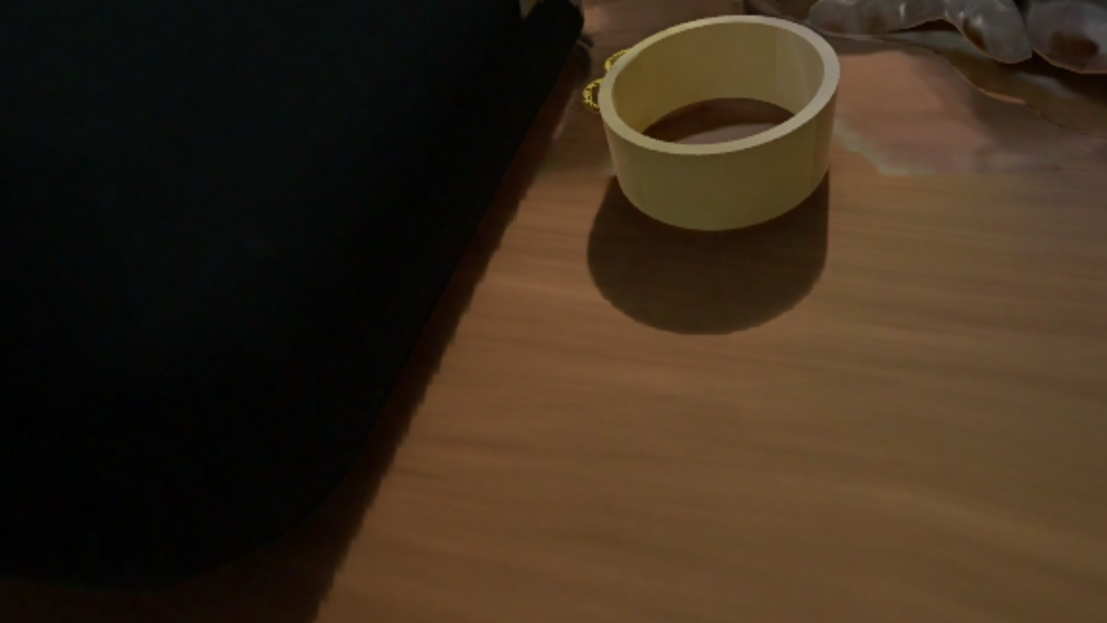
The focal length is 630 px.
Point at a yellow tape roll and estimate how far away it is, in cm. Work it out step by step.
Position in the image: (712, 195)
Edge pixels: (603, 123), (834, 123)
Apparent size = 834 − 603 = 231 px
Physical size ≈ 8.1 cm
Depth = focal length × physical size ÷ apparent size = 630 × 8.1 ÷ 231 = 22.1 cm
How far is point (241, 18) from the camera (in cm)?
15.8
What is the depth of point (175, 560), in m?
0.153
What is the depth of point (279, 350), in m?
0.153
